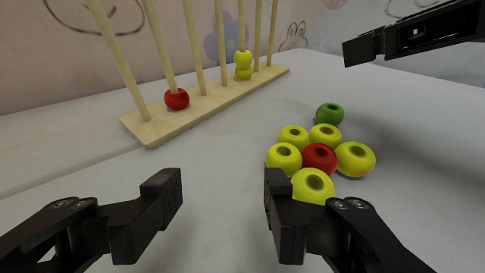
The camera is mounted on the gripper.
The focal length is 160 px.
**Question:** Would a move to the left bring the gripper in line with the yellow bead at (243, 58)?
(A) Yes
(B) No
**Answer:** (B)

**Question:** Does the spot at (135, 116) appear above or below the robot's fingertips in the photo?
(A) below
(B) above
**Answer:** (B)

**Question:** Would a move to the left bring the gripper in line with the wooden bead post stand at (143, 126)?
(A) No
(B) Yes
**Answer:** (B)

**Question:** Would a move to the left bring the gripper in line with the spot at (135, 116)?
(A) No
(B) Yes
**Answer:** (B)

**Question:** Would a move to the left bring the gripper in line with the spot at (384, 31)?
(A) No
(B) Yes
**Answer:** (A)

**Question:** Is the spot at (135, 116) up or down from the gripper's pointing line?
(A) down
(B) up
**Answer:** (B)

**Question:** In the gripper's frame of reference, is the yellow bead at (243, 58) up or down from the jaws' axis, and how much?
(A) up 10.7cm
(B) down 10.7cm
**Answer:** (A)

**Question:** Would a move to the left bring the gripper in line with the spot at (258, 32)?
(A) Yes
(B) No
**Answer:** (B)

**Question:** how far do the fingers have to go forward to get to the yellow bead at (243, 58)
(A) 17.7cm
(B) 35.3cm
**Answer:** (A)

